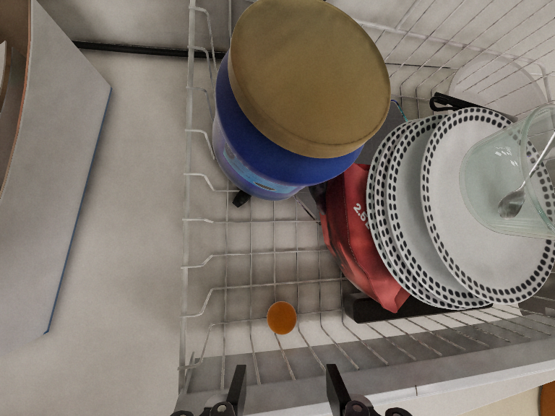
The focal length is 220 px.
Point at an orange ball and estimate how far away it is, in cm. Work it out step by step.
Location: (281, 310)
Edges: (266, 318), (297, 318)
Span in pixels = 297 − 266 = 31 px
Actual span ≈ 3.9 cm
Distance from the camera = focal length × actual span ÷ span in pixels = 220 × 3.9 ÷ 31 = 27.7 cm
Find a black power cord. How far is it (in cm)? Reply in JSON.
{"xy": [137, 50], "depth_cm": 30.6}
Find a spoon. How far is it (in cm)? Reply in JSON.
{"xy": [549, 144], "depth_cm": 26.4}
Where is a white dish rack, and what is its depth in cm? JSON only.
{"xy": [491, 362], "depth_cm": 23.9}
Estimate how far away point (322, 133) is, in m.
0.17
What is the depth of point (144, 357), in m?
0.28
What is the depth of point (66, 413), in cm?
25.5
